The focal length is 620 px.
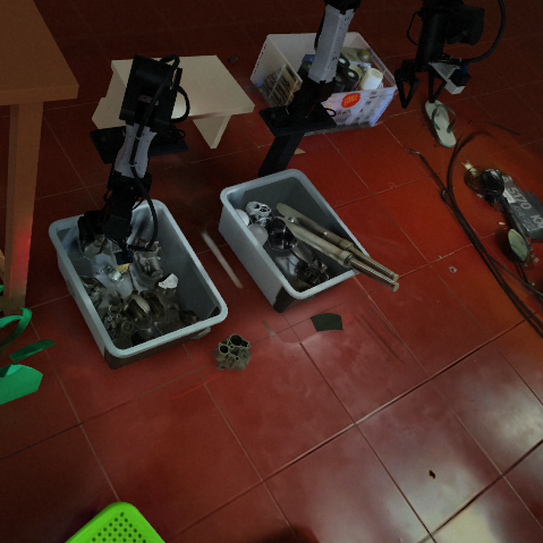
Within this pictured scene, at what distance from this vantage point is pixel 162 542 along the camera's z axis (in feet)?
3.596

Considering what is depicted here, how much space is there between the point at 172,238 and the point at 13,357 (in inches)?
20.00

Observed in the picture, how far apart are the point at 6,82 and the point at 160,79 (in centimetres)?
38.0

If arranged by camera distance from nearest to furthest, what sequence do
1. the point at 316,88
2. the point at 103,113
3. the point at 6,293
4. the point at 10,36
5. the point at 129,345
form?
the point at 10,36
the point at 6,293
the point at 129,345
the point at 316,88
the point at 103,113

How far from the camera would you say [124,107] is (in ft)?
3.586

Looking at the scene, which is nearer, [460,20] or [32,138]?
[32,138]

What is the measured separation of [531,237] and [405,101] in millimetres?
1091

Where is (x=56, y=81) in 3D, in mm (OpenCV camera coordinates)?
(-286, -252, 807)

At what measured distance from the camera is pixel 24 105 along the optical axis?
889mm

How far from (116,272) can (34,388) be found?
0.394 metres

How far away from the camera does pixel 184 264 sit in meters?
1.529

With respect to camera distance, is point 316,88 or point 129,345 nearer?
point 129,345

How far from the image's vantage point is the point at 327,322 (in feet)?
5.587

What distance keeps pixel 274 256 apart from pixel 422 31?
70.8 cm

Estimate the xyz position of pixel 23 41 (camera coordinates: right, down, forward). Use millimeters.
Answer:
(-338, -313, 827)

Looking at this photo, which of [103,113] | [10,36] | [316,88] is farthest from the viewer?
[103,113]

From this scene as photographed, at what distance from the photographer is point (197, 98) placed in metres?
1.726

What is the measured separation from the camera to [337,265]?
1.805 m

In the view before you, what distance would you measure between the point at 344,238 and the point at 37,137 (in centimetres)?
99.8

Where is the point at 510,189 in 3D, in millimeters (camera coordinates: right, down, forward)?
(915, -313, 2414)

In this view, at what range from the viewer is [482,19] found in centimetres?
132.7

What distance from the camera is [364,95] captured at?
2.123m

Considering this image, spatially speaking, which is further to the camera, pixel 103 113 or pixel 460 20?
pixel 103 113
